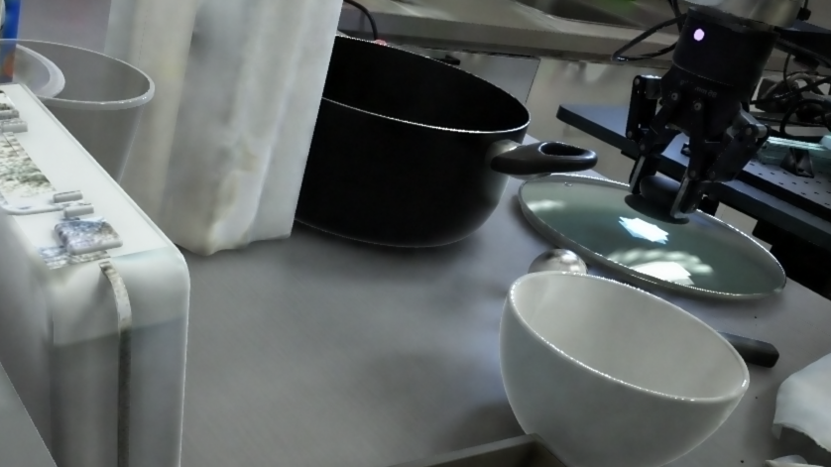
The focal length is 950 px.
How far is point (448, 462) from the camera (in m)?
0.44
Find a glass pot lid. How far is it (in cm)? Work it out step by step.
Pixel: (645, 243)
Endpoints: (519, 187), (786, 276)
Apparent size = √((786 - 519)² + (276 - 187)²) = 281 px
Physical size ≈ 24.6 cm
Distance from the camera = focal length · physical size / apparent size = 950 · 24.6 / 281 = 83.2 cm
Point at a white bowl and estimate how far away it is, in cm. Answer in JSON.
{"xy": [623, 377], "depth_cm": 56.9}
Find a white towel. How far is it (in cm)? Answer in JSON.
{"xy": [828, 401], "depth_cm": 61.2}
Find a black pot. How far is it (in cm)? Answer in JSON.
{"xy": [437, 157], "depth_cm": 68.5}
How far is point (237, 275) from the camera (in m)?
0.63
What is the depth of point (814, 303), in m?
0.84
